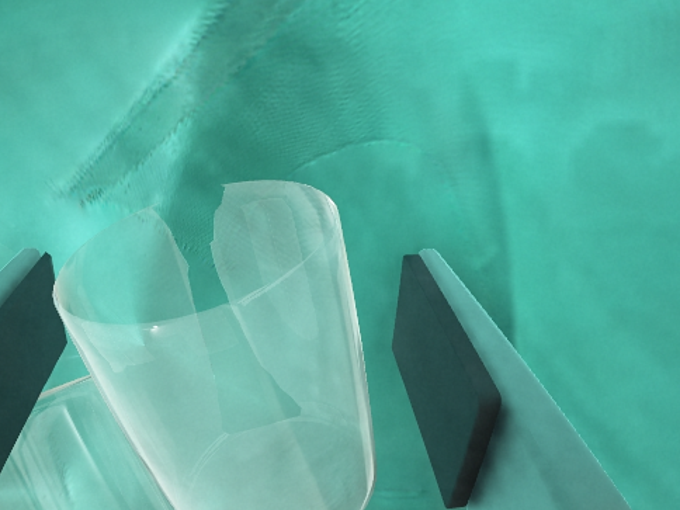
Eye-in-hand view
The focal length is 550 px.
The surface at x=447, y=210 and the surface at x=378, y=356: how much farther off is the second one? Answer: 0.027 metres
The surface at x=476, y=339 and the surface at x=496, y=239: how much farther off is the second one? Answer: 0.041 metres
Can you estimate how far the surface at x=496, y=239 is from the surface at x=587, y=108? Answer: 0.041 metres
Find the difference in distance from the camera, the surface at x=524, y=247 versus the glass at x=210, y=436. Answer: 0.030 metres
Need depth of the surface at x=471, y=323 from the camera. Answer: 0.079 metres
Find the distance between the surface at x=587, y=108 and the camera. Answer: 0.081 metres
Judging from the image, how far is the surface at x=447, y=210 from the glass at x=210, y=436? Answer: 0.069 metres
